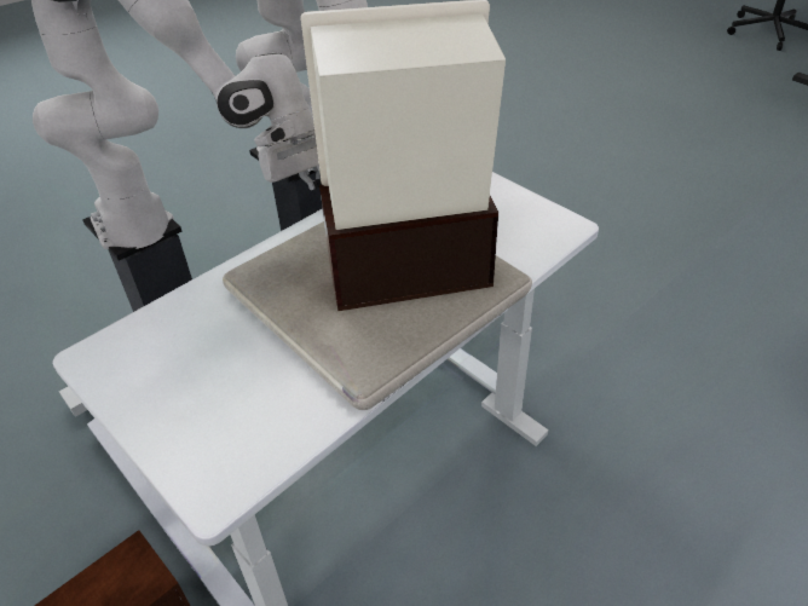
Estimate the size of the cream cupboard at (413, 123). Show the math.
Physical size ~ 40.6 cm
Opposite edges: (398, 4), (425, 217)
Size in the image = sqrt((425 - 398)**2 + (217 - 4)**2) = 215 px
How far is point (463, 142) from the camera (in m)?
1.279
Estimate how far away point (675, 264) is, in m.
3.011
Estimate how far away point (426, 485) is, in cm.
217.7
